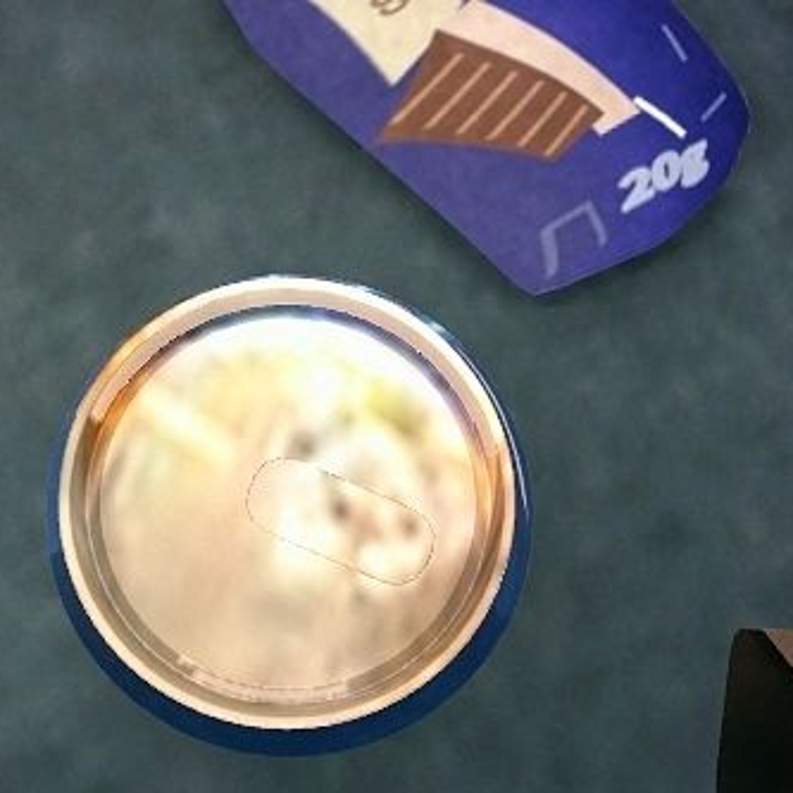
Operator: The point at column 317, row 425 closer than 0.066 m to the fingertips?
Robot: yes
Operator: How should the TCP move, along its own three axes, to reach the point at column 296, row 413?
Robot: 0.001 m left, then 0.019 m up, then 0.038 m forward
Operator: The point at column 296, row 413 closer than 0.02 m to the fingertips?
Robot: no
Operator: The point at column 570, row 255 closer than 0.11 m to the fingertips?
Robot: no
